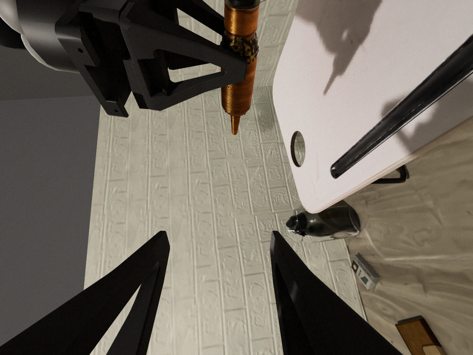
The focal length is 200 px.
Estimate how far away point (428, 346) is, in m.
0.469
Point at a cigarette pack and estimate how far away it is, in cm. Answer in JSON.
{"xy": [368, 274], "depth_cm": 62.8}
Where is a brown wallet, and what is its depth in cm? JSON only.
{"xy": [425, 344], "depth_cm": 47.4}
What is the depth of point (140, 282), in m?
0.079
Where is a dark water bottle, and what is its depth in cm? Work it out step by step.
Position in the image: (334, 221)
Edges: (290, 229), (358, 218)
Span in the image = sqrt((358 - 290)^2 + (229 - 218)^2) = 69 px
Real span ≈ 22.7 cm
Depth = focal length * real span / span in the image = 200 * 22.7 / 69 = 65.8 cm
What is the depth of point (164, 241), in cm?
10.2
